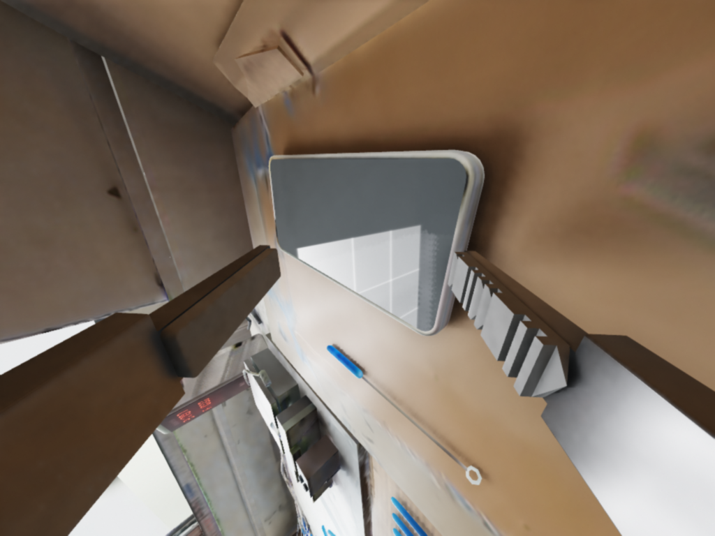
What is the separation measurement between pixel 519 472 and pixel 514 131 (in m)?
0.14

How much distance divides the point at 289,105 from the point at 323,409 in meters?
0.29

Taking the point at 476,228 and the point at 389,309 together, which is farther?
the point at 389,309

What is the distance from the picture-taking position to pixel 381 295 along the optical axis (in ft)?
0.39

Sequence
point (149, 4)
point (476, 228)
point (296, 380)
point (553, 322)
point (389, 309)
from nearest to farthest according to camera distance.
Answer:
1. point (553, 322)
2. point (476, 228)
3. point (389, 309)
4. point (149, 4)
5. point (296, 380)

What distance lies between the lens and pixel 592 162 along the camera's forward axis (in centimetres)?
6.1

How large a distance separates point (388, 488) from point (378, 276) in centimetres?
21.7

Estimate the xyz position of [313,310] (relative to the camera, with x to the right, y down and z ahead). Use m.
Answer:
(-0.041, 0.041, 0.212)

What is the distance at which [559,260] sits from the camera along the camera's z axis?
7.1 cm

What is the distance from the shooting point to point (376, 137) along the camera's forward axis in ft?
0.36

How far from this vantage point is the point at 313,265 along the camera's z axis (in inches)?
6.63

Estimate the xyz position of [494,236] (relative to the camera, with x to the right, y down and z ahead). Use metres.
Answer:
(0.051, -0.012, 0.083)

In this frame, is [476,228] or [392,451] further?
[392,451]

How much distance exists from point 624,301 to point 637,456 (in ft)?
0.19

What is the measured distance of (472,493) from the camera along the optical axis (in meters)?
0.12

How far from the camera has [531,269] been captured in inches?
3.03

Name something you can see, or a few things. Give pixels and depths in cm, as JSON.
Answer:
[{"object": "thin rod", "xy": [355, 368], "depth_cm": 17.4}, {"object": "grey phone", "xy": [366, 227], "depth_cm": 11.6}]

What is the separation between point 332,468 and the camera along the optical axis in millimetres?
258
